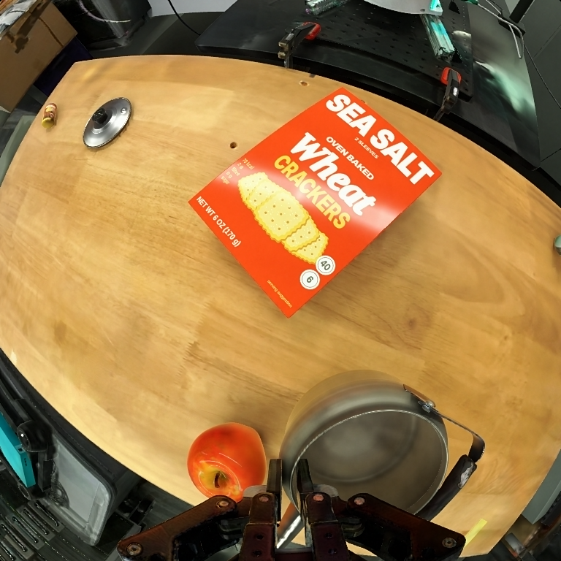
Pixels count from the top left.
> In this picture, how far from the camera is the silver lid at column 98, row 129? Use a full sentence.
Along the camera's viewing axis, the silver lid at column 98, row 129 is 29.8 centimeters out.
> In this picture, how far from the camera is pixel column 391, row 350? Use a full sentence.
Along the camera's viewing axis, pixel column 391, row 350 is 26.1 centimeters out.
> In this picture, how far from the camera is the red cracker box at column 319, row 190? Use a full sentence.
Along the camera's viewing axis, the red cracker box at column 319, row 190 is 22.0 centimeters out.
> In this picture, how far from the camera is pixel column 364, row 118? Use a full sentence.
Along the camera's viewing axis, pixel column 364, row 118 is 22.3 centimeters out.
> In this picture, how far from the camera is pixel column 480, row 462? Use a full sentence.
Along the camera's viewing axis, pixel column 480, row 462 is 23.7 centimeters out.
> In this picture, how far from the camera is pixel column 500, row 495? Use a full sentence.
Along the camera's viewing axis, pixel column 500, row 495 is 22.5 centimeters out.
